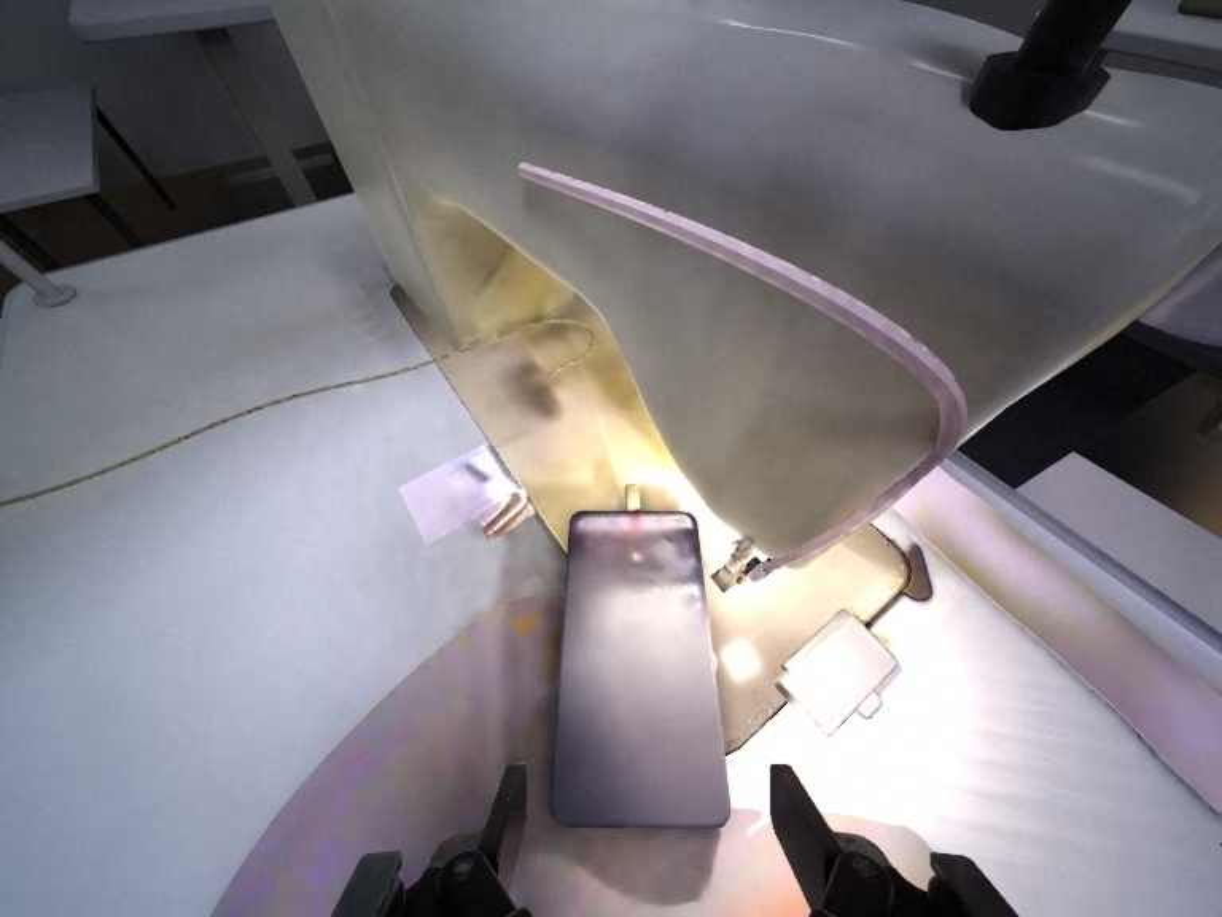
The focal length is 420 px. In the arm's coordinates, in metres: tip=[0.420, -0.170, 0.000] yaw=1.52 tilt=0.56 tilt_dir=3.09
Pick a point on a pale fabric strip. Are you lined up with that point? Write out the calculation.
Pale fabric strip: pixel (1120, 661)
Spot straight below the gripper: (640, 763)
Offset right in the picture ≈ 0.257 m
Offset up in the picture ≈ 0.044 m
Picture right, in the arm's axes = (cos(yaw), sin(yaw)) = (cos(1.52), sin(1.52)) = (0.051, 0.999)
Picture up, in the arm's axes = (-sin(yaw), cos(yaw)) = (-0.999, 0.051)
Move = offset right × picture right + offset up × picture up = 0.257 × (0.051, 0.999) + 0.044 × (-0.999, 0.051) = (-0.031, 0.259) m
Goal = tip + move = (0.420, -0.170) + (-0.031, 0.259) = (0.389, 0.089) m
Distance to move = √((-0.031)² + 0.259²) = 0.261 m
Lined up (within 0.02 m)? 0.261 ≥ 0.02, so no
